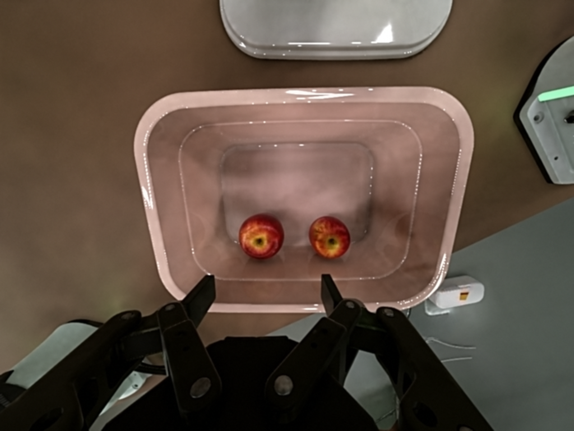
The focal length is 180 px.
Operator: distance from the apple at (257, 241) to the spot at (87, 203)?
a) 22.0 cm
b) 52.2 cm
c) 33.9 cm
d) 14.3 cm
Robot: c
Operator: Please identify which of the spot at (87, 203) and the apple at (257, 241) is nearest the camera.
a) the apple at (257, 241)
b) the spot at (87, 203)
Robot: a
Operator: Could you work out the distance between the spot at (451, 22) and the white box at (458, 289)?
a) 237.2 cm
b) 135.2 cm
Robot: b
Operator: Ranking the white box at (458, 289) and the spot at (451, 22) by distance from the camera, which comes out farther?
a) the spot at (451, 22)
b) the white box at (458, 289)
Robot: b
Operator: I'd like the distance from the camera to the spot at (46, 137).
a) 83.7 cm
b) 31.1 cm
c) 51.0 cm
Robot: b
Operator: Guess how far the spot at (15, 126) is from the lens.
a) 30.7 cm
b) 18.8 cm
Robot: a
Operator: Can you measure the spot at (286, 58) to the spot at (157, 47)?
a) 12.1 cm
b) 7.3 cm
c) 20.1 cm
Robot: c
